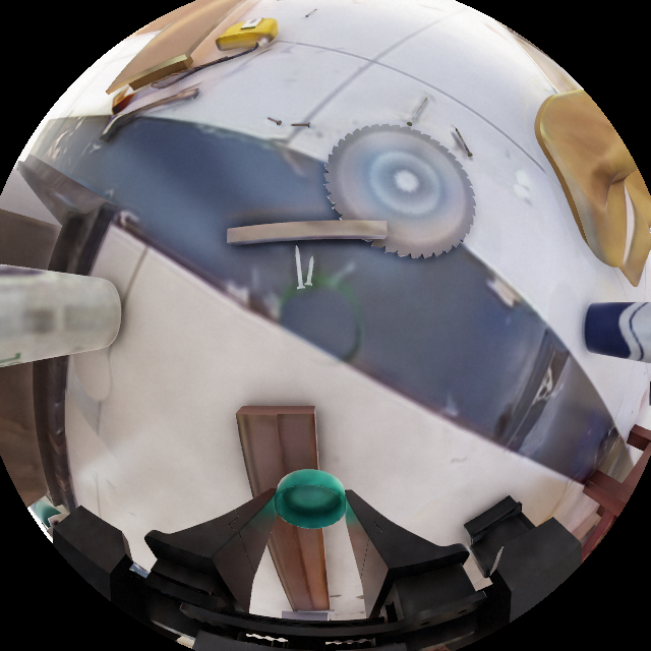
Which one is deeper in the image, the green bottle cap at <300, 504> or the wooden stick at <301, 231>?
Probably the wooden stick.

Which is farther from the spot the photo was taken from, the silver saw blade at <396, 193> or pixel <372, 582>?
The silver saw blade at <396, 193> is deeper.

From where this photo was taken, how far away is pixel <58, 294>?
About 3.3 inches from the camera.

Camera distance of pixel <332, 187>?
5.8 inches or so.

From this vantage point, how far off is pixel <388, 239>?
It's 5.9 inches away.

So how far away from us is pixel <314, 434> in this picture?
Depth: 5.7 inches.

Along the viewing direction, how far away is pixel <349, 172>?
Its depth is about 5.8 inches.

